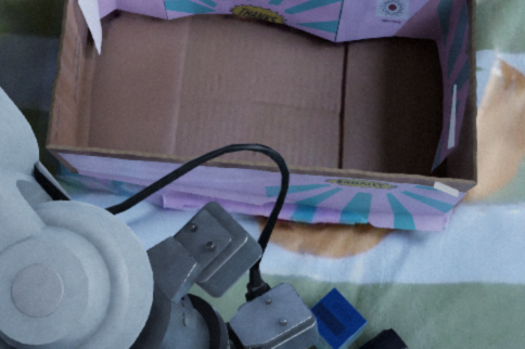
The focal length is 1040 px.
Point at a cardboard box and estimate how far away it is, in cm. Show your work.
Pixel: (324, 72)
Endpoints: (56, 61), (477, 110)
Size in the image = sqrt((477 - 56)**2 + (110 - 61)**2) = 424 px
Real size ~ 33.3 cm
Distance = focal length * real size / size in the image = 1040 * 33.3 / 424 = 81.7 cm
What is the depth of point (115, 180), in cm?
84.4
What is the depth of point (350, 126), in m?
0.887
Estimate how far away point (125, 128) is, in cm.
86.6
